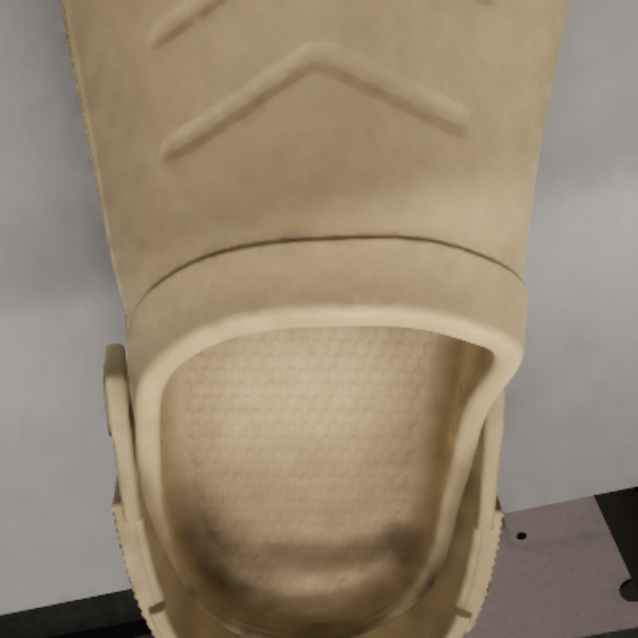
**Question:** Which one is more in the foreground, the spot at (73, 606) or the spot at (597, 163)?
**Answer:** spot at (597, 163)

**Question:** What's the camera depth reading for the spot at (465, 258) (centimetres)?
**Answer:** 13.2

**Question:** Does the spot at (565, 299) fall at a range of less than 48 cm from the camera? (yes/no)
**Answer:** yes

